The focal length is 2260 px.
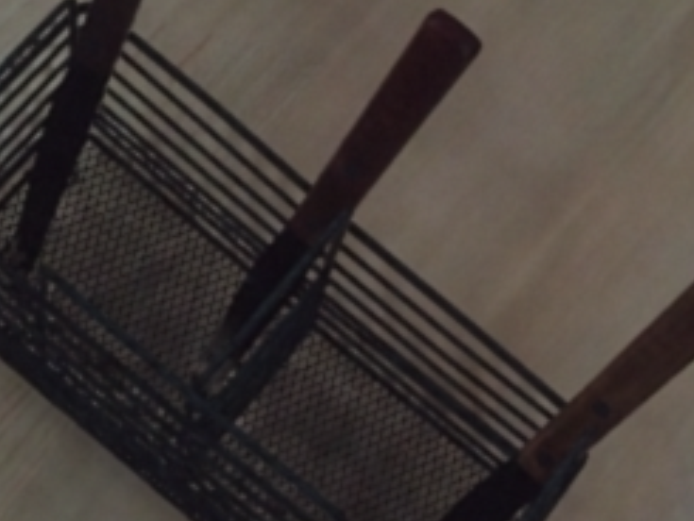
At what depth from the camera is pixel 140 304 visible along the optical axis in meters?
0.784

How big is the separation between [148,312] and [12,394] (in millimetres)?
54

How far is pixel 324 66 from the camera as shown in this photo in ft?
2.695

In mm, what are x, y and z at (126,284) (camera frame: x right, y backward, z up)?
(-73, -753, -8)

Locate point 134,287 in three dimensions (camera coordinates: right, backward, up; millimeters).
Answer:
(-73, -786, -9)

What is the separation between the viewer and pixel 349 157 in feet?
2.084

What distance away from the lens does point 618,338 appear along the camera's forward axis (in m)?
0.804

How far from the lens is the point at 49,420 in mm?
767

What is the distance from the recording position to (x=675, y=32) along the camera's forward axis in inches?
33.27

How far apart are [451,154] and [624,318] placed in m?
0.086

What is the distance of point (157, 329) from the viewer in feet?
2.565

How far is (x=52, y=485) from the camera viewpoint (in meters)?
0.760

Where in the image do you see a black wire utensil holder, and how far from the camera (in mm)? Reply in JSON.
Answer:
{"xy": [287, 338], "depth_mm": 706}
